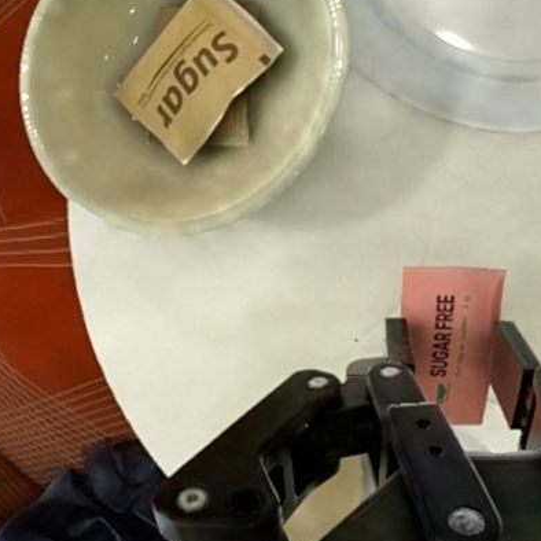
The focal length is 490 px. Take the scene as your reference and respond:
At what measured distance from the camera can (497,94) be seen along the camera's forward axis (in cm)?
19.3

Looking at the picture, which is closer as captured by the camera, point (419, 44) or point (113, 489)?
point (419, 44)

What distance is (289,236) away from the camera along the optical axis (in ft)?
0.782

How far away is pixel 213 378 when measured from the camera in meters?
0.272

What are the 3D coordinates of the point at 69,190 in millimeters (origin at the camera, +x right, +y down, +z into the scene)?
(-81, -34, 184)

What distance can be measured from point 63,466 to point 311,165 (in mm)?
687

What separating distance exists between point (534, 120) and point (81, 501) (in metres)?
0.732

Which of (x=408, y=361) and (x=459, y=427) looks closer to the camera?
(x=408, y=361)

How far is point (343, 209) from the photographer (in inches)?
9.00

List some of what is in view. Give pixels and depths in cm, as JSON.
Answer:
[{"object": "brown sugar packet", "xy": [210, 63], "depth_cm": 19.3}]

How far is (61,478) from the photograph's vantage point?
2.211ft

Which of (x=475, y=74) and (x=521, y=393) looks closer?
(x=521, y=393)

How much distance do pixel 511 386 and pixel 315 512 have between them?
0.614 ft

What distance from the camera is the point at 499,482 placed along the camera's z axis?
7.8 centimetres

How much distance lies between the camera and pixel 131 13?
0.659 ft

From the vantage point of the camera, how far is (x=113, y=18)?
0.649 feet

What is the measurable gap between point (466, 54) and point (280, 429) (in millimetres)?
175

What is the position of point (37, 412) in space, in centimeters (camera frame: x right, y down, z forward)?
(-36.3, 20.0, 66.9)
